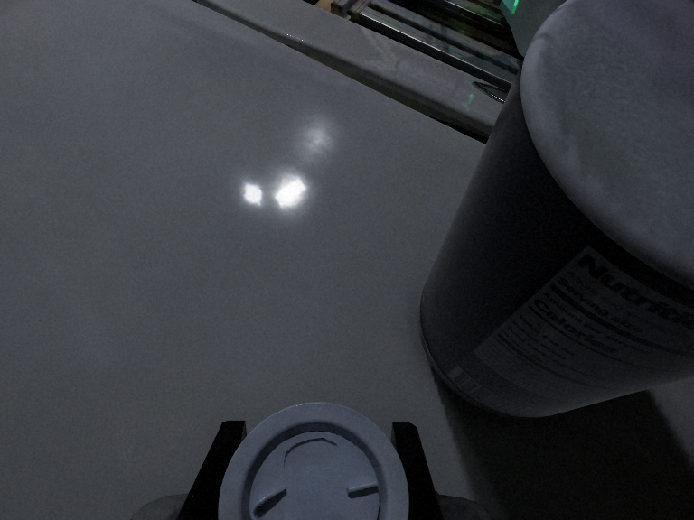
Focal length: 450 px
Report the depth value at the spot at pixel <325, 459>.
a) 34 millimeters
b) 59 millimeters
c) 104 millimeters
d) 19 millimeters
c
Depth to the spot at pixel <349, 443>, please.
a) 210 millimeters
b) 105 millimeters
b
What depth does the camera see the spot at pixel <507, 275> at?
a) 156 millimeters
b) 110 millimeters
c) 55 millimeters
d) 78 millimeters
b
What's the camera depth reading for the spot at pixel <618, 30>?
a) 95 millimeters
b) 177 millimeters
a
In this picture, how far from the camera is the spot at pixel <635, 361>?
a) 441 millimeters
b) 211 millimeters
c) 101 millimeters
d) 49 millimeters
c
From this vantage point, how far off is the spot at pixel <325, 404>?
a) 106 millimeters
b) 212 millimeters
a
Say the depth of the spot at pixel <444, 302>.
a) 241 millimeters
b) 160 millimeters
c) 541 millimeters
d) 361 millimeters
b
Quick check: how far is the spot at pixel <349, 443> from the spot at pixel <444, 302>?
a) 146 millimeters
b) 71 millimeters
b
